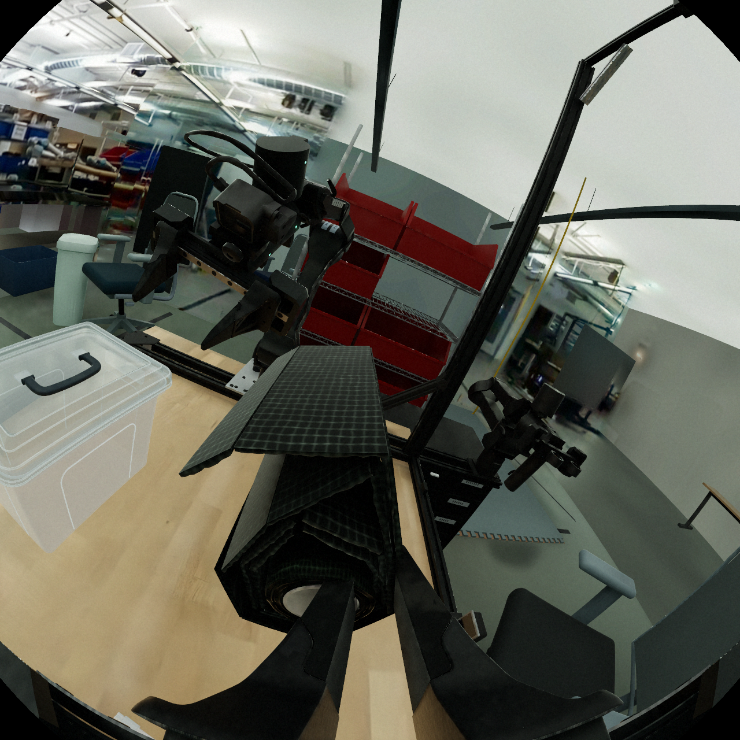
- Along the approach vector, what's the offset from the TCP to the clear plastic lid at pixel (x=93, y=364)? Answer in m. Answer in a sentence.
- The fingertips would come level with the clear plastic lid after a forward move of 0.193 meters.
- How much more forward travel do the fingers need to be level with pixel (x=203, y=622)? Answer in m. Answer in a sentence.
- The gripper's remaining advance to be level with pixel (x=203, y=622) is 0.080 meters.
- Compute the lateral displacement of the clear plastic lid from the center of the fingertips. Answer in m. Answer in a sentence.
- The left/right displacement of the clear plastic lid relative to the tool tip is 0.308 meters to the left.
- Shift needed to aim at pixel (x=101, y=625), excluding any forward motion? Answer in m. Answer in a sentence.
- To face pixel (x=101, y=625) head-on, the hand should translate 0.268 meters to the left and 0.210 meters down.
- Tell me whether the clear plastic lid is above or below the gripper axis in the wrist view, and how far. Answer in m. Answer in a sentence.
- On the wrist cam picture, the clear plastic lid is away from where the fingers aim, vertically, by 0.006 meters up.
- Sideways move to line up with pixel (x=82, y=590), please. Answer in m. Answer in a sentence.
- The lateral offset of pixel (x=82, y=590) from the gripper fingertips is 0.303 meters to the left.
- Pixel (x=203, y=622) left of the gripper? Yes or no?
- yes
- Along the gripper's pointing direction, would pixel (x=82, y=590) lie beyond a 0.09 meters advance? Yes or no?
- no
